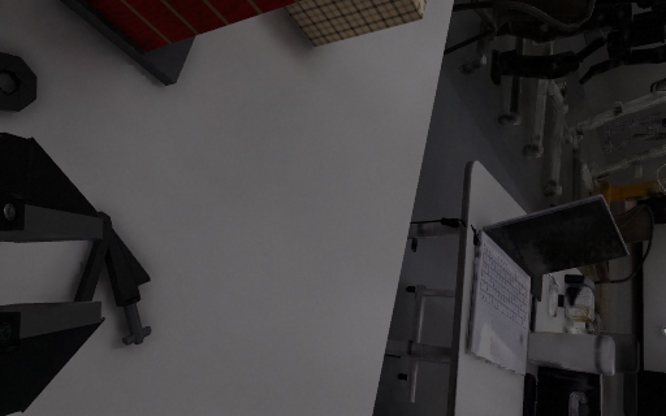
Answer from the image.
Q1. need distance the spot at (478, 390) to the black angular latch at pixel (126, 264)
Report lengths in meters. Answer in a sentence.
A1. Going straight from the spot at (478, 390) to the black angular latch at pixel (126, 264) covers 0.902 meters.

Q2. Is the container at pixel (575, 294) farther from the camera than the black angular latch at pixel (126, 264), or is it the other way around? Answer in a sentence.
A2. Of the pair the container at pixel (575, 294) and the black angular latch at pixel (126, 264), the one farther out is the container.

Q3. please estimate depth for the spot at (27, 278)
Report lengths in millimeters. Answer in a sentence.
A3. The spot at (27, 278) has a depth from the camera of 251 millimeters.

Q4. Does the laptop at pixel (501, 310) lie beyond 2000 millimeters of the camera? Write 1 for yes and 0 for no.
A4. 0

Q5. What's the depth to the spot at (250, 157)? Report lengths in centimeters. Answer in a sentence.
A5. The spot at (250, 157) lies at roughly 38.1 centimeters from the camera.

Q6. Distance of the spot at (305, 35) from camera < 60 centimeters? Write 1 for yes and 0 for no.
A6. 1

